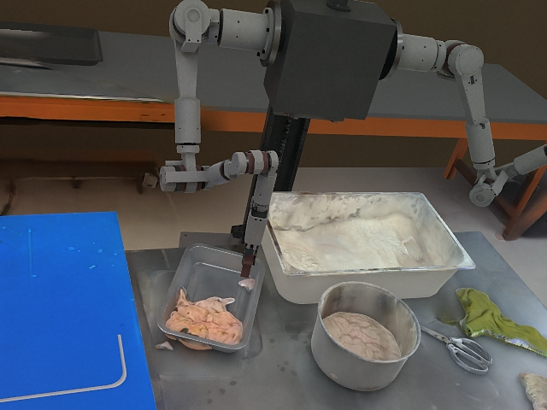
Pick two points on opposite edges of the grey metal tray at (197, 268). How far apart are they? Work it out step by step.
True size ~ 21.1 cm
Edge pixels: (170, 286), (256, 308)
Size in pixels = sqrt((256 - 170)**2 + (308 - 286)**2) = 89 px
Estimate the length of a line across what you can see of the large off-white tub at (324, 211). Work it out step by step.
True size ~ 54.3 cm
Edge pixels: (262, 248), (463, 248)
Size in pixels = 463 - 262 = 201 px
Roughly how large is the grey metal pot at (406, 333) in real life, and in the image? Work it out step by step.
True size ~ 23.1 cm
Edge pixels: (318, 303), (402, 366)
Size in pixels = sqrt((402 - 318)**2 + (366 - 303)**2) = 105 px
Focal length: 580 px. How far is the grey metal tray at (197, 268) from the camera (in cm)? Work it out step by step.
Distance from the camera = focal length * true size / size in pixels = 580 * 21.1 / 89 = 137.5 cm
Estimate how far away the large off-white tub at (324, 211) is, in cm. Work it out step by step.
Distance from the camera = focal length * true size / size in pixels = 580 * 54.3 / 201 = 156.7 cm
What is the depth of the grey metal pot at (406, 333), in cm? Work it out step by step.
Distance from the camera = focal length * true size / size in pixels = 580 * 23.1 / 105 = 127.6 cm
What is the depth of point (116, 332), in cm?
116.7
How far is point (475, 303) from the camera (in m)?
1.573
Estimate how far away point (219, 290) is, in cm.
144.8
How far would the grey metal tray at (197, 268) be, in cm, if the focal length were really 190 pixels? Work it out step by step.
Distance from the camera = focal length * true size / size in pixels = 190 * 21.1 / 89 = 45.0 cm
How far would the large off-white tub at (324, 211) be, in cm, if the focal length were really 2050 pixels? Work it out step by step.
Distance from the camera = focal length * true size / size in pixels = 2050 * 54.3 / 201 = 553.8 cm
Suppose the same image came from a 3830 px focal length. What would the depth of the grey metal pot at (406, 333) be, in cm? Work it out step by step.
Distance from the camera = focal length * true size / size in pixels = 3830 * 23.1 / 105 = 842.6 cm
